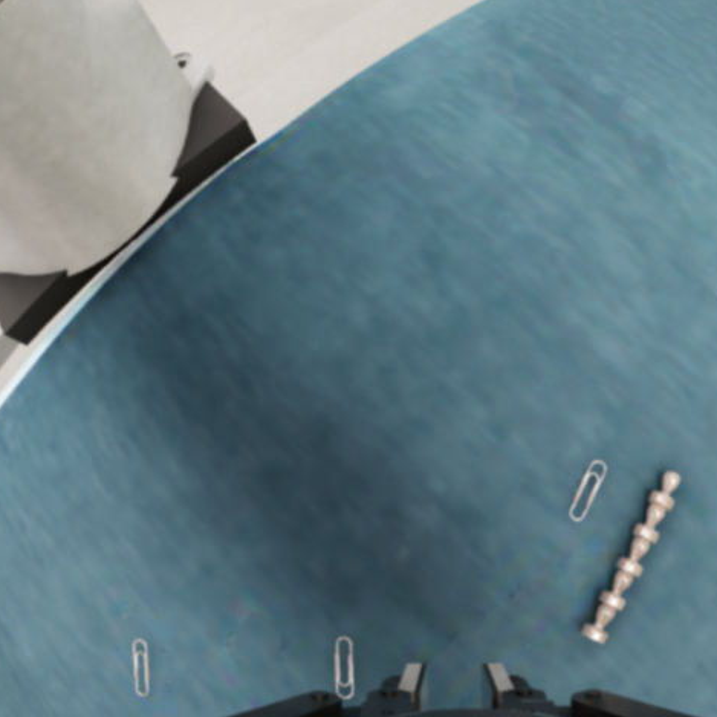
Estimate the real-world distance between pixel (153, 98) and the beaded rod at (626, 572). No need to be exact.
about 31 centimeters

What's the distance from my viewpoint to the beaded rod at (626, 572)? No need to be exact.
about 21 centimeters

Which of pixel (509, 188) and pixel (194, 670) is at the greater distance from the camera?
pixel (509, 188)

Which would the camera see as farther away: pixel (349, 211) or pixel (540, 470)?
pixel (349, 211)

